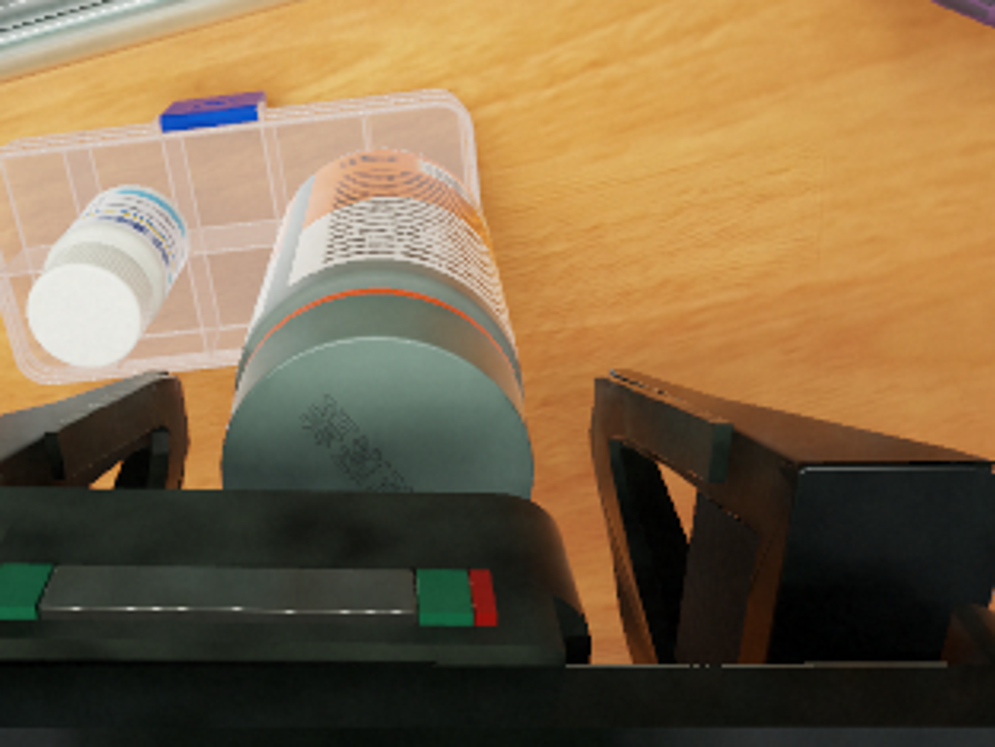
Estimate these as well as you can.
Question: alignment move for the small white pill bottle at 119,227?
Answer: 5.9 centimetres left, 1.0 centimetres up

Question: what in-plane offset gets the end effector aligned with the large pill bottle at 430,249 in the wrist cam view
Answer: 0.8 centimetres right, 1.9 centimetres up

Question: Compute the x-y correction (end-effector frame, no approach) needed to point the gripper at pixel 348,74.
Answer: 1.0 centimetres left, 3.3 centimetres up

Question: In the wrist view, how should the gripper be shifted to sit in line with pixel 990,170?
Answer: 16.1 centimetres right, 0.8 centimetres up

Question: The gripper must shift which way to line up with pixel 112,262, left or right?
Answer: left

